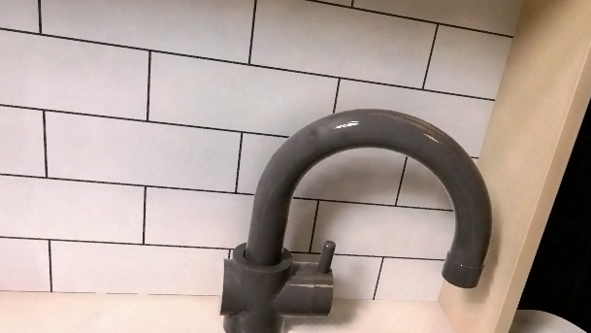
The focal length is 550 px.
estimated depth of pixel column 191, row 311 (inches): 13.0
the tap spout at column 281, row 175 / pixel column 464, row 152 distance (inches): 3.6
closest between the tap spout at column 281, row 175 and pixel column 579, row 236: tap spout at column 281, row 175
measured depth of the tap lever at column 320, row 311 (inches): 12.1
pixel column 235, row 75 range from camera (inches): 11.8
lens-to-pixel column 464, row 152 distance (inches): 10.4
